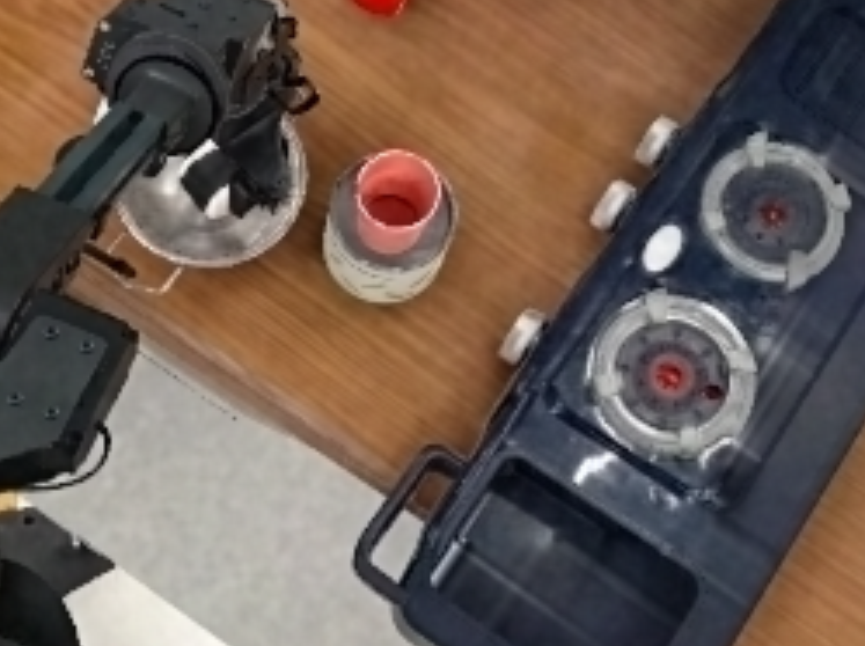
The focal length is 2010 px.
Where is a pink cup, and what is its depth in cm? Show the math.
Position in the image: (404, 196)
Edges: (370, 245), (415, 156)
Apparent size = √((415 − 370)² + (245 − 156)²) = 100 px
Physical size ≈ 5.0 cm
Distance = focal length × physical size / apparent size = 2010 × 5.0 / 100 = 100.5 cm
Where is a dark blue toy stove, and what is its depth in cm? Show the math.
Position in the image: (706, 491)
Edges: (583, 274), (847, 451)
Apparent size = √((847 − 583)² + (451 − 274)²) = 318 px
Physical size ≈ 16.1 cm
Distance = focal length × physical size / apparent size = 2010 × 16.1 / 318 = 101.8 cm
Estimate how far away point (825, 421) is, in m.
1.022
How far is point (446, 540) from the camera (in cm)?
96.6
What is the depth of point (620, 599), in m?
1.005
